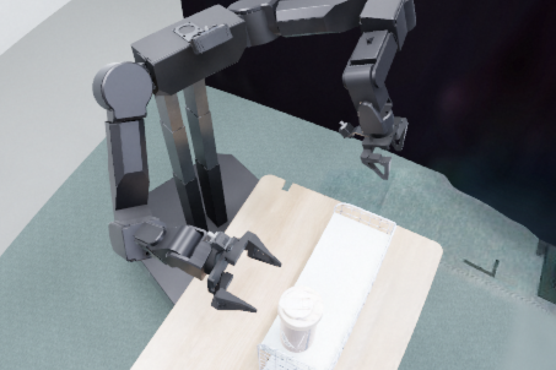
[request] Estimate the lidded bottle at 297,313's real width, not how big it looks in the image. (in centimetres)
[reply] 7.3cm
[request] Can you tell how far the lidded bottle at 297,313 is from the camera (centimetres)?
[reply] 80.5cm
